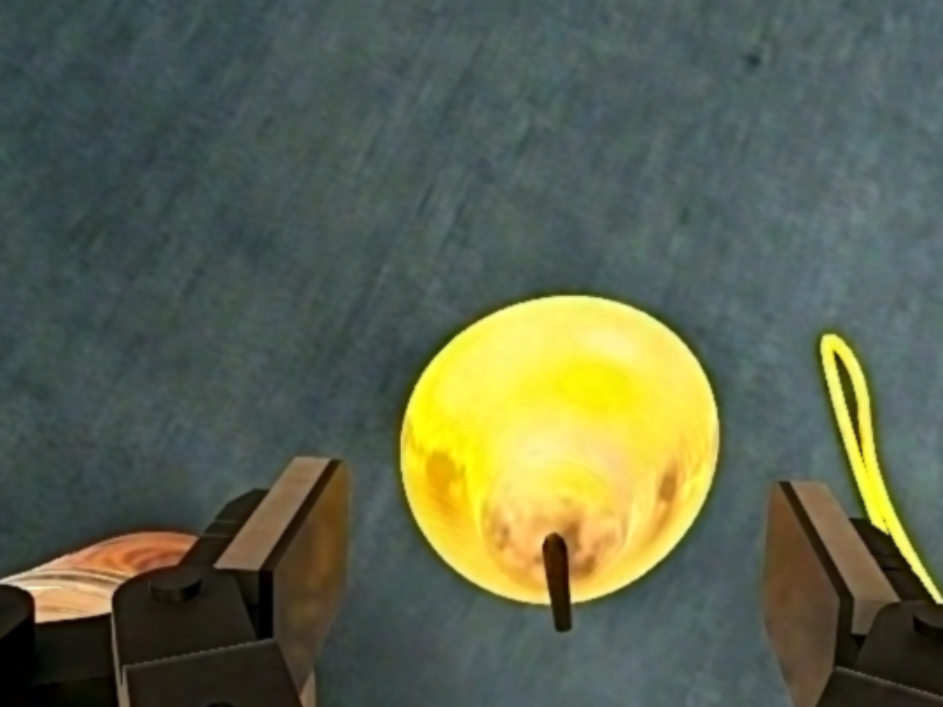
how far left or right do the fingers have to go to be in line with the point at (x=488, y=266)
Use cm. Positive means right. -2
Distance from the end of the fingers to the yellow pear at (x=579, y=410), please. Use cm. 5
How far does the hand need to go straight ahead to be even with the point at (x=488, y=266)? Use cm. 13
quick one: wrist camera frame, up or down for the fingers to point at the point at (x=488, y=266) up
